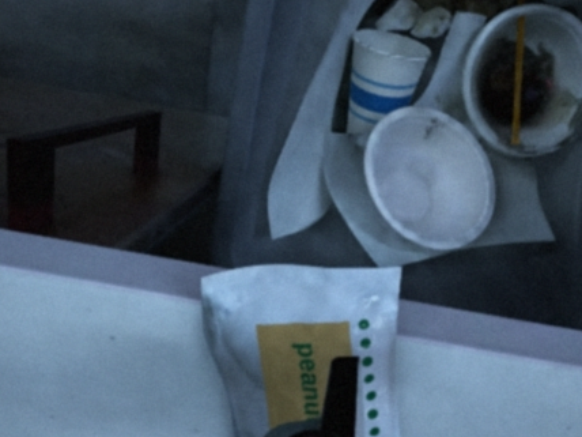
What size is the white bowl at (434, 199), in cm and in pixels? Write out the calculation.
Actual size ≈ 15.4 cm
Opposite edges: (376, 125), (482, 231)
Size in pixels = sqrt((482 - 376)^2 + (231 - 125)^2) = 150 px
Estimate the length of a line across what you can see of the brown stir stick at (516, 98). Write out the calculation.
Actual size ≈ 13.1 cm
Opposite edges: (515, 144), (520, 16)
Size in pixels = sqrt((520 - 515)^2 + (144 - 16)^2) = 128 px
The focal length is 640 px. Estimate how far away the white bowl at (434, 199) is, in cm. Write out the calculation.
Depth = focal length * actual size / size in pixels = 640 * 15.4 / 150 = 65.7 cm
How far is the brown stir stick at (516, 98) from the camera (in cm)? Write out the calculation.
Depth = focal length * actual size / size in pixels = 640 * 13.1 / 128 = 65.5 cm
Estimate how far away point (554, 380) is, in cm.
22.8
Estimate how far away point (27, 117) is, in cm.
65.0
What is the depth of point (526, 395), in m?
0.23
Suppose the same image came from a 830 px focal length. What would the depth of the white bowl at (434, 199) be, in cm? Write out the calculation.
Depth = focal length * actual size / size in pixels = 830 * 15.4 / 150 = 85.2 cm
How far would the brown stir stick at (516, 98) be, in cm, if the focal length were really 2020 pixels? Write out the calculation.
Depth = focal length * actual size / size in pixels = 2020 * 13.1 / 128 = 206.7 cm
